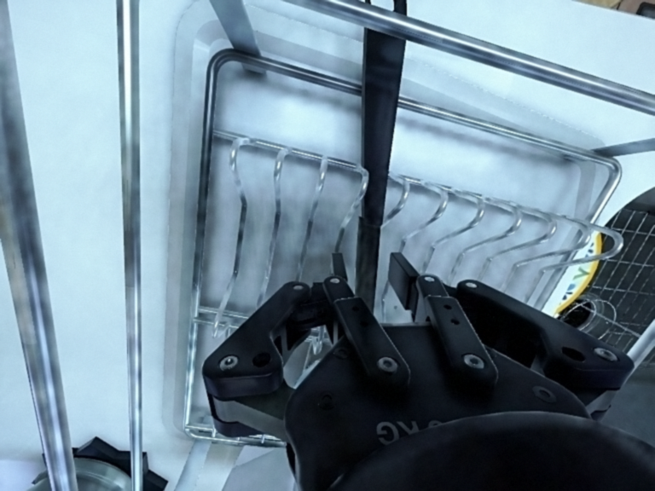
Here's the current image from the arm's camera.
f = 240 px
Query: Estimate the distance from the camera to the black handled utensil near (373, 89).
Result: Maybe 13.0 cm.
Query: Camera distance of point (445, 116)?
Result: About 15.6 cm.
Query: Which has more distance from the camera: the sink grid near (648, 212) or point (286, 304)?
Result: The sink grid near (648, 212) is further.
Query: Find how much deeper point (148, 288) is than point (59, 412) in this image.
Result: It's 12.2 cm deeper.
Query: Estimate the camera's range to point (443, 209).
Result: It's roughly 13.9 cm from the lens.
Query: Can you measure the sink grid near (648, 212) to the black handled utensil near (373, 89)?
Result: It's about 64.1 cm.
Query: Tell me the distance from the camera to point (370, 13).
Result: Somewhere near 8.9 cm.
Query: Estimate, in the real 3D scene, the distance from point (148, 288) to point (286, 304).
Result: approx 18.5 cm
